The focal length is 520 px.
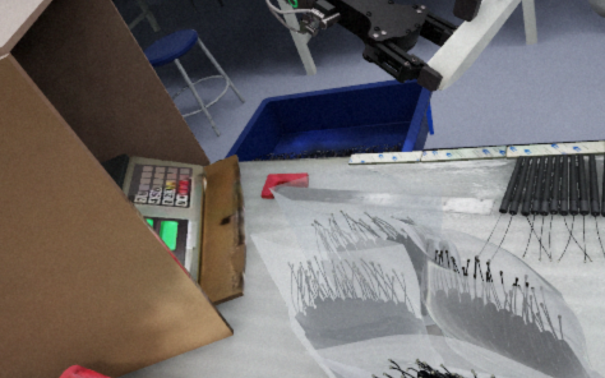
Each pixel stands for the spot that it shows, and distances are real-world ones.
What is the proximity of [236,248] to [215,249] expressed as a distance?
0.124 feet

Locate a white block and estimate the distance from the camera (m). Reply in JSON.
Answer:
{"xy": [471, 32], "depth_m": 0.435}

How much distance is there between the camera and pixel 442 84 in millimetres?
476

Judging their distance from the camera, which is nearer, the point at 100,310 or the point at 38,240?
the point at 38,240

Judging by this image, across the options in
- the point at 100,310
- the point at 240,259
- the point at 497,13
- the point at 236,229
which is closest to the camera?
the point at 497,13

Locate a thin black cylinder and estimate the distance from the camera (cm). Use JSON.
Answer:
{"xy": [563, 212], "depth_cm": 59.1}

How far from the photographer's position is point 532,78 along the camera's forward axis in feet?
6.853

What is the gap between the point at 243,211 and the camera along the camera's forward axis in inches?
31.98

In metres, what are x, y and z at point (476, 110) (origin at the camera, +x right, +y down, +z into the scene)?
(0.691, -0.311, 2.068)

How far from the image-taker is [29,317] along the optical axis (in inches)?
22.28

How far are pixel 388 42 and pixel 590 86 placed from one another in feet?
5.770

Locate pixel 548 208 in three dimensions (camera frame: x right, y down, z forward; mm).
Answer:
(284, 23, 601)

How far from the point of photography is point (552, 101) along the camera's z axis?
194.2 centimetres

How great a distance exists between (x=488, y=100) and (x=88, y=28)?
168.0cm

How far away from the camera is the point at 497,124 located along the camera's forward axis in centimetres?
195.8

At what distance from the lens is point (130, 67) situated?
845 mm

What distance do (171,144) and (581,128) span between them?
1.464 m

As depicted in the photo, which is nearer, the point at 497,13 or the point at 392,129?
the point at 497,13

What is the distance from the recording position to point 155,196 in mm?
820
